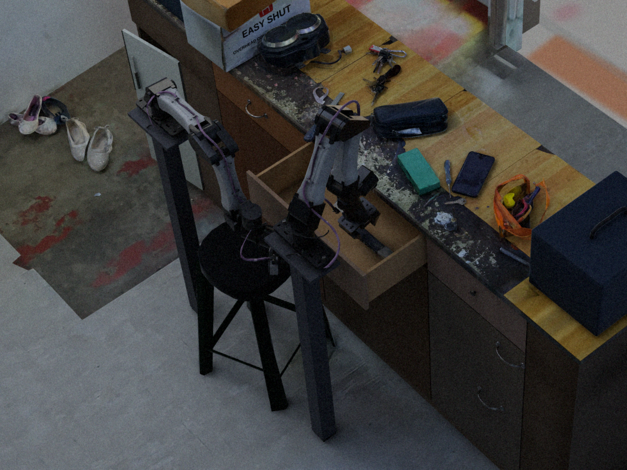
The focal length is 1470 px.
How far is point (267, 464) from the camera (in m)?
4.65
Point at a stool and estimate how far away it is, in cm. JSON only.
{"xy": [268, 370], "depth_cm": 465.2}
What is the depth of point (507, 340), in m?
4.03
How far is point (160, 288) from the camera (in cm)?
515.9
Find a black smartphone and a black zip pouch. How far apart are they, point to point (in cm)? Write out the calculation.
Black smartphone: at (469, 178), depth ≈ 415.9 cm
Black zip pouch: at (407, 125), depth ≈ 428.6 cm
Gap in the image plane ≈ 23.1 cm
Depth gap = 428.6 − 415.9 = 12.7 cm
Total distance = √(gap in the image plane² + depth gap²) = √(23.1² + 12.7²) = 26.4 cm
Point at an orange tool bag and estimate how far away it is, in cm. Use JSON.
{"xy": [508, 224], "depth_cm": 397.5}
